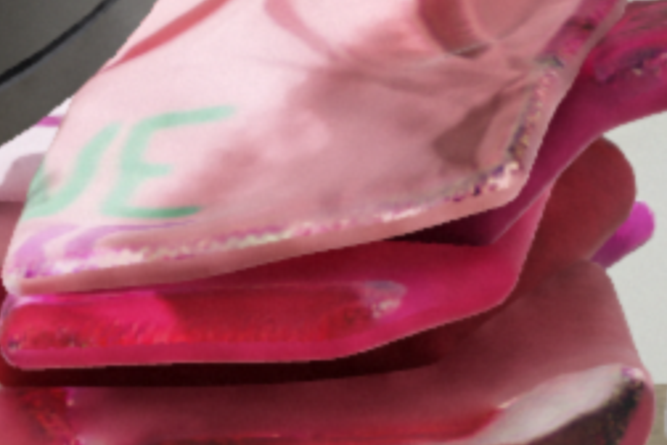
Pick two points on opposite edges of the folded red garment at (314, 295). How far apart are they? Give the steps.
Real size ≈ 10.9 cm
Endpoints: (5, 359), (526, 252)
Size in the image = √((526 − 5)² + (359 − 252)²) = 532 px
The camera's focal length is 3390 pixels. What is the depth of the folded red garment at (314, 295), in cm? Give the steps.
Distance from the camera = focal length × real size / size in the image = 3390 × 10.9 / 532 = 69.5 cm
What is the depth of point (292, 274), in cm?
69.1
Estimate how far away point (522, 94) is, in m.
0.688
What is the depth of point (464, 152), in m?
0.674
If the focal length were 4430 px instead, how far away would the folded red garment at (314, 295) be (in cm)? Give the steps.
Distance from the camera = focal length × real size / size in the image = 4430 × 10.9 / 532 = 90.8 cm
